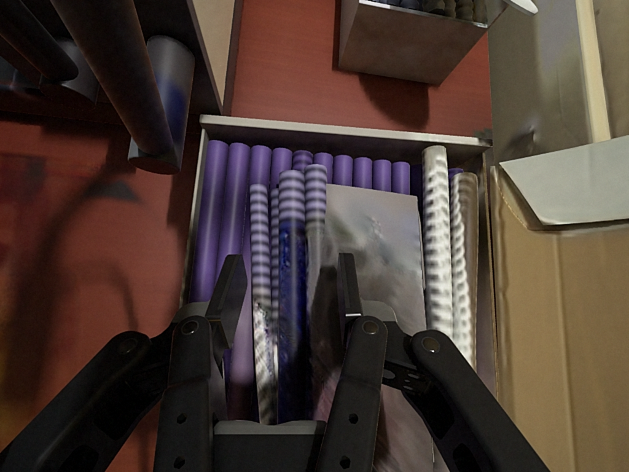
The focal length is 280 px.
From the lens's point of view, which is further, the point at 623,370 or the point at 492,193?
the point at 492,193

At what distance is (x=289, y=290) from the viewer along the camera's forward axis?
0.508ft

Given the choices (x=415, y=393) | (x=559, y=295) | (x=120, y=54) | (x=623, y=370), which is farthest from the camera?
(x=559, y=295)

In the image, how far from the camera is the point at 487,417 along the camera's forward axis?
0.234ft

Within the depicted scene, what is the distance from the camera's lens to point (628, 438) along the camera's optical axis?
13.7 cm

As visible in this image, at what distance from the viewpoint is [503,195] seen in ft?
0.634

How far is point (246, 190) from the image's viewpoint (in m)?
0.189

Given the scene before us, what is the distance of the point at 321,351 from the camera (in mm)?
150

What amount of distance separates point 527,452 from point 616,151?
0.571 feet

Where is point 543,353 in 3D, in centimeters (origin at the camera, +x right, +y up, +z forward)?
(13.7, -7.0, 16.6)

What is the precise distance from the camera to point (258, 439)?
7.0 centimetres

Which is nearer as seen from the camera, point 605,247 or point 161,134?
point 161,134

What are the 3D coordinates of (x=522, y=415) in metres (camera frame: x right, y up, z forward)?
(0.126, -0.109, 0.168)

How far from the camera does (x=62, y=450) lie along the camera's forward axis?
0.070 meters

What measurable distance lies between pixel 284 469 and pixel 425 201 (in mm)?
162

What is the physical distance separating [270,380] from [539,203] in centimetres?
19.3

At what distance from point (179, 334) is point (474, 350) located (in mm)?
165
